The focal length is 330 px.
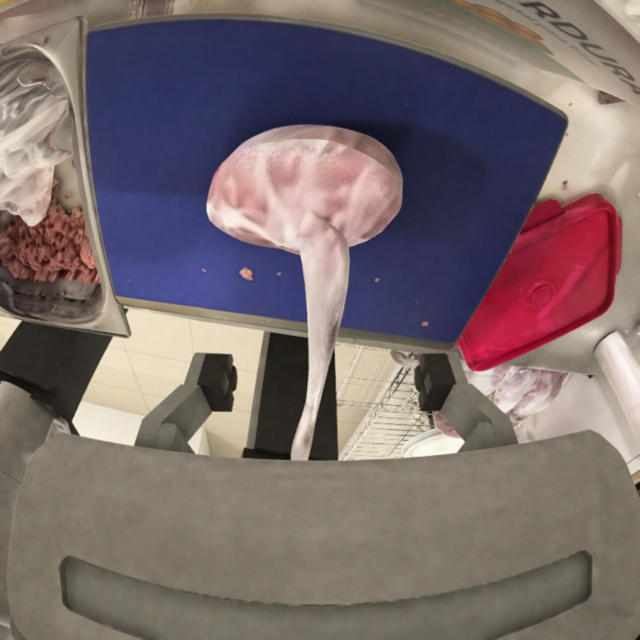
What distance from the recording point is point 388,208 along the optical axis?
14.4 centimetres

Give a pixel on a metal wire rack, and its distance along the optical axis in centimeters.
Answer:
(397, 377), 73.7 centimeters

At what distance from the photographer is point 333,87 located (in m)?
0.15

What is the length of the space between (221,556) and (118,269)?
0.810 feet

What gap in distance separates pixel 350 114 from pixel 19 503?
0.23 m

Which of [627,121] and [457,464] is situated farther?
[627,121]

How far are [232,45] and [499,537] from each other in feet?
0.78

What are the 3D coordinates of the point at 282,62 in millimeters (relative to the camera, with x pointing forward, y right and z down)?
(142, -20, -141)

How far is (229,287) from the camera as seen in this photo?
0.823ft

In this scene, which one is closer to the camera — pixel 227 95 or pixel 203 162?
pixel 227 95

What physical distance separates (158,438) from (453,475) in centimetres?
8.8

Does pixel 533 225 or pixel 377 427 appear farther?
pixel 377 427

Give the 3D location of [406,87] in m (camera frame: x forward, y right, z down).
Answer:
(0.150, 0.049, -0.132)

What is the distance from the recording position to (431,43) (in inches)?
8.16

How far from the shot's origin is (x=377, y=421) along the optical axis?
1967 millimetres

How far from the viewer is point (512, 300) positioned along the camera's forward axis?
0.39m

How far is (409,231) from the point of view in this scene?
21.6cm

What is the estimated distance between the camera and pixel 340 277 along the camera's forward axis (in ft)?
0.51
